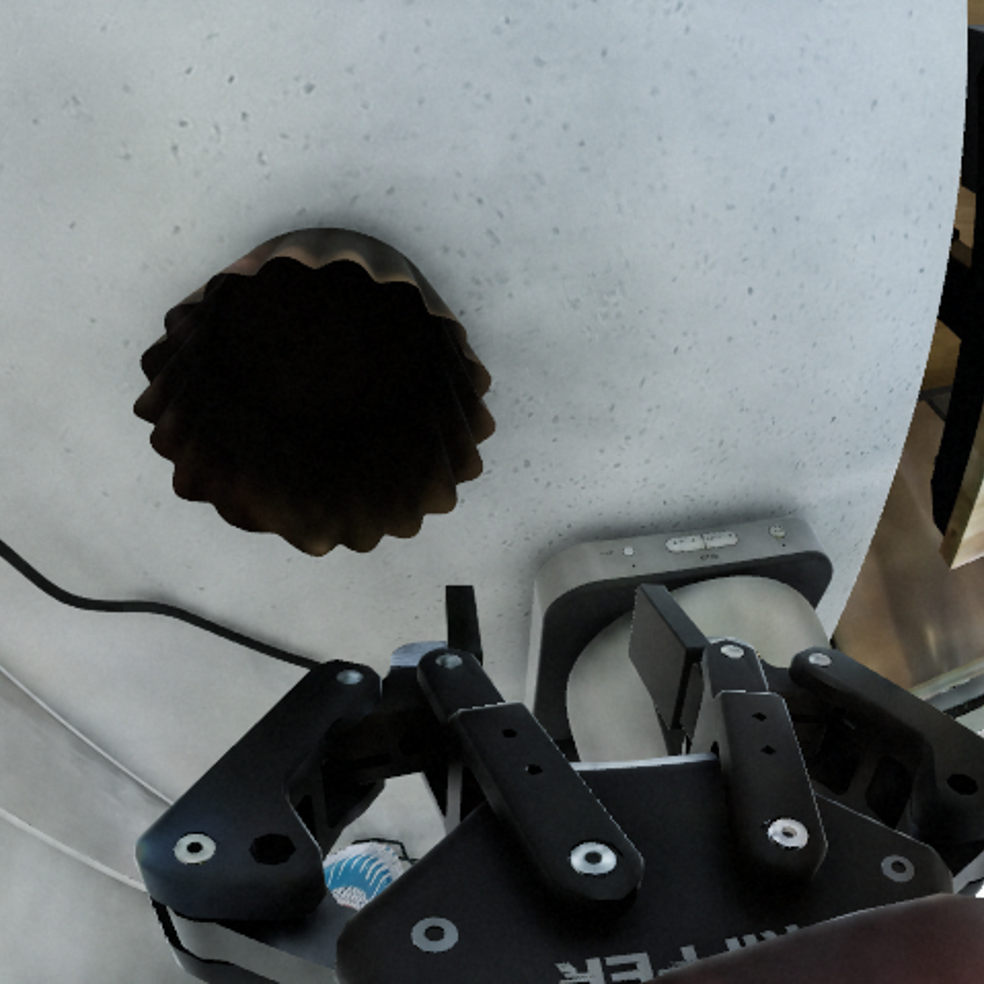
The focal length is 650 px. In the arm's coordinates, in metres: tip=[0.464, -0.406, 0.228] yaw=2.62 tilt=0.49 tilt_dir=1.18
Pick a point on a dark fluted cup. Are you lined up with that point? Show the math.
Dark fluted cup: pixel (342, 438)
Where the gripper would land: (491, 356)
Offset right in the image ≈ -0.064 m
Offset up in the image ≈ -0.036 m
Image right, in the arm's axes = (cos(yaw), sin(yaw)) = (cos(2.62), sin(2.62)) = (-0.867, 0.498)
Image up, in the arm's axes = (-sin(yaw), cos(yaw)) = (-0.498, -0.867)
Move = offset right · image right + offset up · image up = -0.064 · (-0.867, 0.498) + (-0.036) · (-0.498, -0.867) = (0.073, -0.001) m
Target = tip + move = (0.464, -0.406) + (0.073, -0.001) = (0.537, -0.407) m
Distance to move = √(0.073² + (-0.001)²) = 0.073 m
Lined up (within 0.02 m)? 0.073 ≥ 0.02, so no
